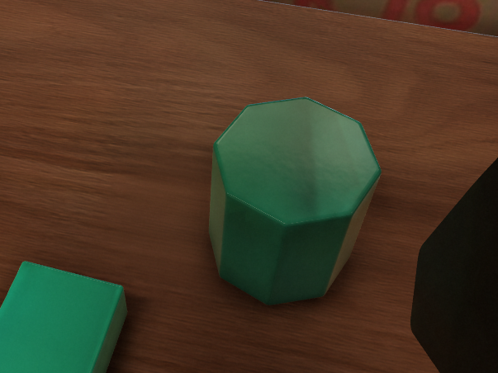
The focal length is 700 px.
Prompt: Is the green block at (304, 171) right of the gripper or left of it?
Response: right

Prompt: Pixel (43, 129), left of the hand or right of it?
Response: left

Prompt: Teleop check — nudging the hand 0.05 m forward, would it still be short of the green block at (304, 171)? (yes/no)
Response: Yes.

Prompt: Sideways distance, fingertips to pixel (351, 261) in meters? Number only. Use signs: + is left.
Response: -0.048

